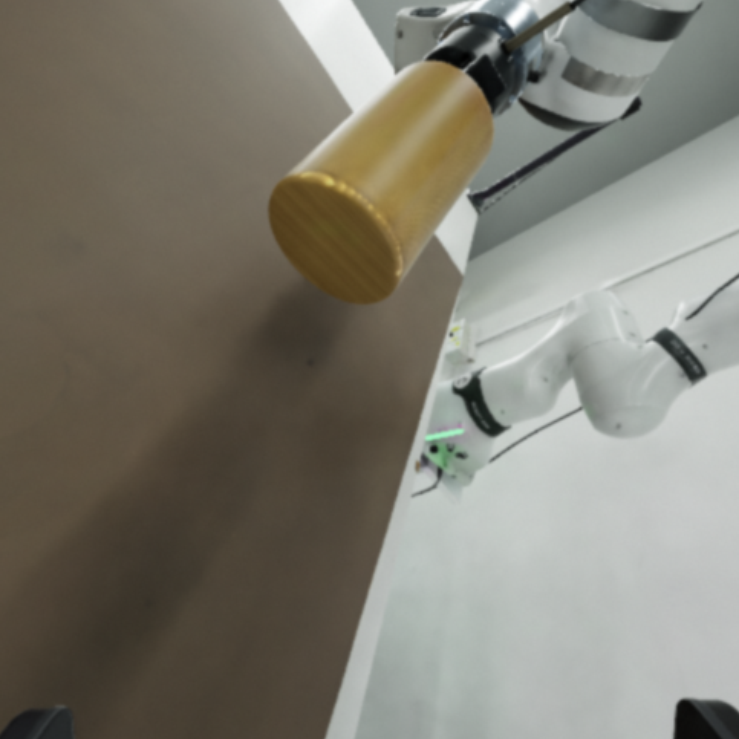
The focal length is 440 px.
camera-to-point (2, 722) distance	24.3 cm
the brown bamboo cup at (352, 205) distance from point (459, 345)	174.9 cm
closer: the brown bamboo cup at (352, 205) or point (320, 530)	the brown bamboo cup at (352, 205)
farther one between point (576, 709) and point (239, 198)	point (576, 709)
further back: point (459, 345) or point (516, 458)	point (459, 345)
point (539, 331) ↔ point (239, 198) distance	152.8 cm
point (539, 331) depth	179.4 cm
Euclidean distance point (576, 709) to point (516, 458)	63.8 cm
